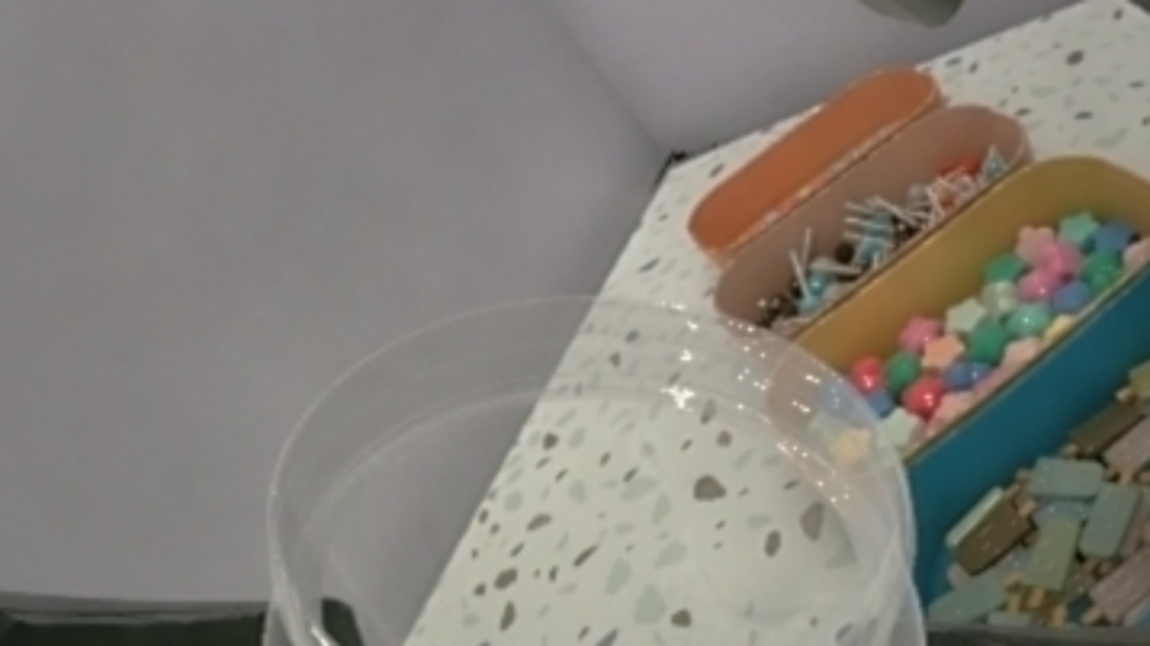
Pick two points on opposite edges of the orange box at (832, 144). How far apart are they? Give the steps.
Real span ≈ 19.4 cm
Endpoints: (696, 244), (929, 74)
Span in the image = √((929 − 696)² + (244 − 74)²) = 288 px
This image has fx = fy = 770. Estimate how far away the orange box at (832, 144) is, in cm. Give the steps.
Distance from the camera = focal length × real span / span in the image = 770 × 19.4 / 288 = 51.9 cm
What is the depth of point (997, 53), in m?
0.509
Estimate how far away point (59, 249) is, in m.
0.360
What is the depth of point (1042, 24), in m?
0.497
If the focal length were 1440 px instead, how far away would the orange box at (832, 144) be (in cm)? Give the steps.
Distance from the camera = focal length × real span / span in the image = 1440 × 19.4 / 288 = 97.0 cm
